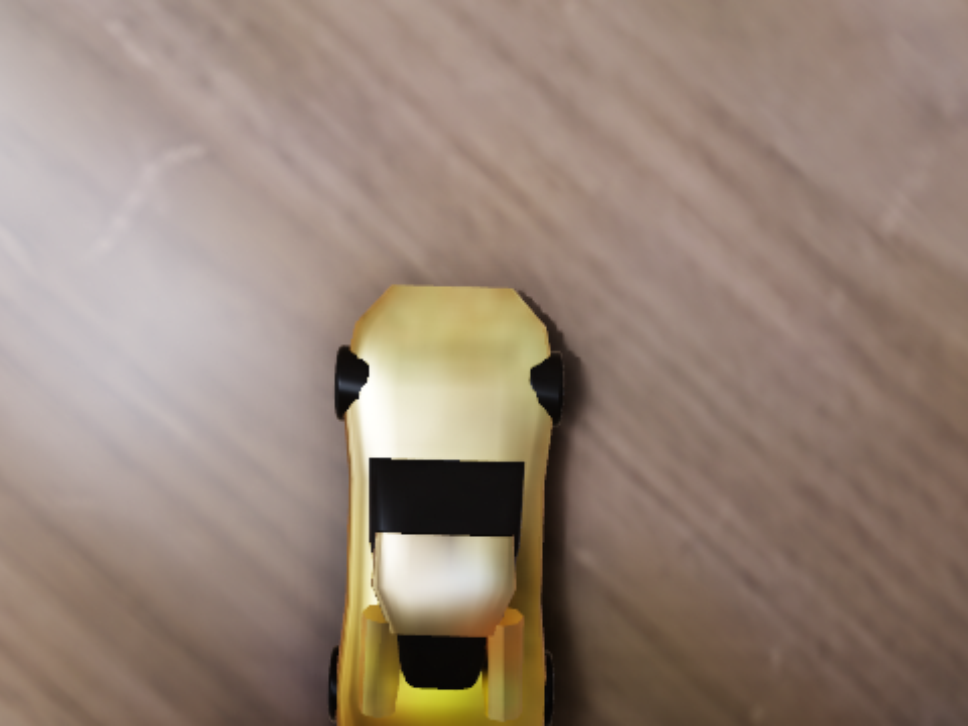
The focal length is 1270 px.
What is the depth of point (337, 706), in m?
0.163
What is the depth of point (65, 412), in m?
0.171
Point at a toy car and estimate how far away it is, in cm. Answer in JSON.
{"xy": [460, 430], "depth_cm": 16.1}
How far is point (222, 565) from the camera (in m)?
0.173
